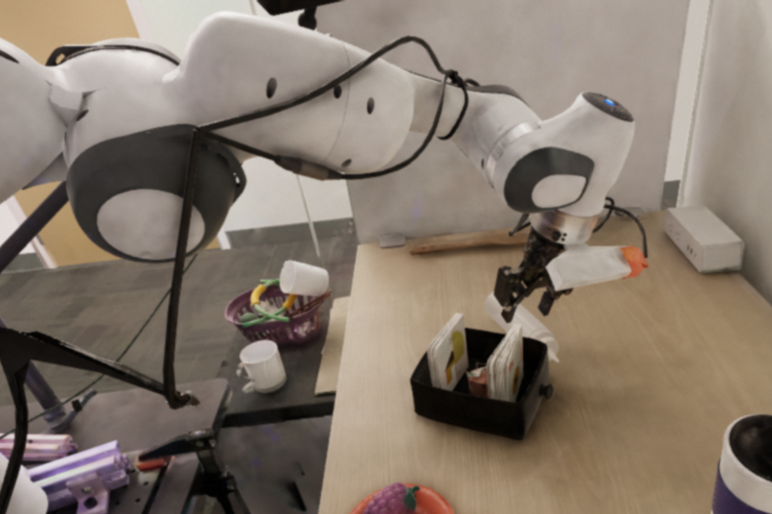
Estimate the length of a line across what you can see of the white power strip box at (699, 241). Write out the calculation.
True size ≈ 9.8 cm
Edges: (686, 256), (721, 220)
Apparent size = √((721 - 686)² + (256 - 220)²) = 50 px
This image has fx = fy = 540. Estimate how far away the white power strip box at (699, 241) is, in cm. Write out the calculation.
Depth = focal length · true size / apparent size = 540 · 9.8 / 50 = 105.8 cm
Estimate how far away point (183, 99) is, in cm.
41.2
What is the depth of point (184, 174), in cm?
39.0
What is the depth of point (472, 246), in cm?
118.9
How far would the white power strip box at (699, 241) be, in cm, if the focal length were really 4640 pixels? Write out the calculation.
Depth = focal length · true size / apparent size = 4640 · 9.8 / 50 = 909.4 cm
